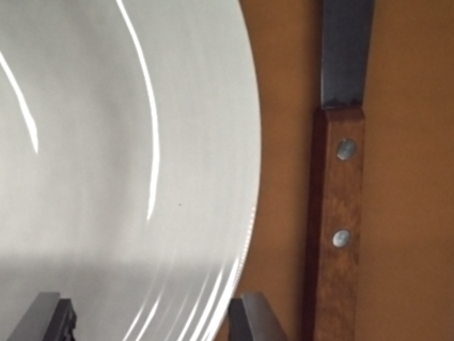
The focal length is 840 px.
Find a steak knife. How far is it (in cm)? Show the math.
Position in the image: (342, 186)
Endpoints: (307, 201), (362, 204)
Size in pixels = √((362 − 307)² + (204 − 201)²) = 55 px
True size ≈ 1.5 cm
Distance = focal length × true size / size in pixels = 840 × 1.5 / 55 = 22.9 cm
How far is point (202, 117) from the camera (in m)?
0.188
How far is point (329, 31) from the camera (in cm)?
21.8
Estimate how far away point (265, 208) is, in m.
0.244
